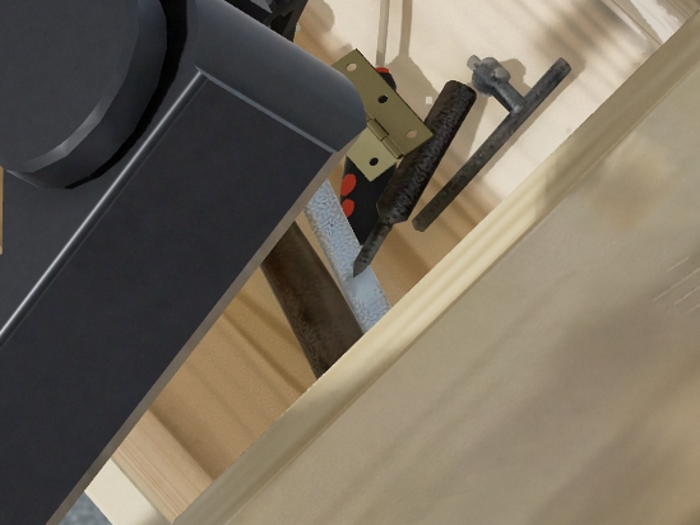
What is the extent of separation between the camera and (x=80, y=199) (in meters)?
1.374

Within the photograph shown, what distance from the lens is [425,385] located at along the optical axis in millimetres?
1606

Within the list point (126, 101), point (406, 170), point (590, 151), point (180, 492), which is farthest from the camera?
point (406, 170)

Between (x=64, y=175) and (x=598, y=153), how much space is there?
28.6 centimetres

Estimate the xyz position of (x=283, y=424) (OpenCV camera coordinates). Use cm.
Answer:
(-2.7, 6.5, 158.3)

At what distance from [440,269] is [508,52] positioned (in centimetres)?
41.3

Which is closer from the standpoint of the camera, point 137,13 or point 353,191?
point 137,13

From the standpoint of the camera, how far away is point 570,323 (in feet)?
5.413

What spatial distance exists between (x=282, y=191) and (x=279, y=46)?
0.176 feet

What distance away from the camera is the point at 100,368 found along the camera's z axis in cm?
139.7

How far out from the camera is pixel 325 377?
158.4 centimetres

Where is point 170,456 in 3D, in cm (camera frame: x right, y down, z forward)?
(-8.4, 9.1, 185.5)

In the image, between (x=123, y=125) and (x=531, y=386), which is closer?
(x=123, y=125)

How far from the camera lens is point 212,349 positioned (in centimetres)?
197.7

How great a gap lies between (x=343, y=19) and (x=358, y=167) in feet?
0.355

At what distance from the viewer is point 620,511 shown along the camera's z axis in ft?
5.866

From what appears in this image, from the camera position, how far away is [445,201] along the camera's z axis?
1951mm

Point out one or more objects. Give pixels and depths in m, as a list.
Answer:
- chuck key [482, 78]: 1.962 m
